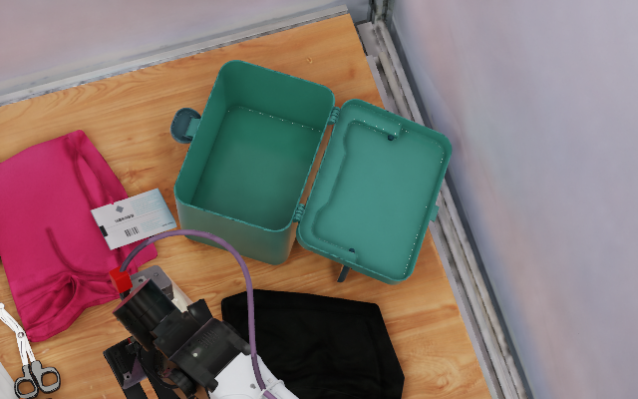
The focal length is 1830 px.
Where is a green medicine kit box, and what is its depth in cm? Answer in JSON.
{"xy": [265, 153], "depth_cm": 244.8}
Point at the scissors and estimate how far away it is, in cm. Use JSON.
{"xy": [24, 347], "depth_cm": 232.8}
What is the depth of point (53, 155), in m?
2.42
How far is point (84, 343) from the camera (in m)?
2.34
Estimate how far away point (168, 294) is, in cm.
208.3
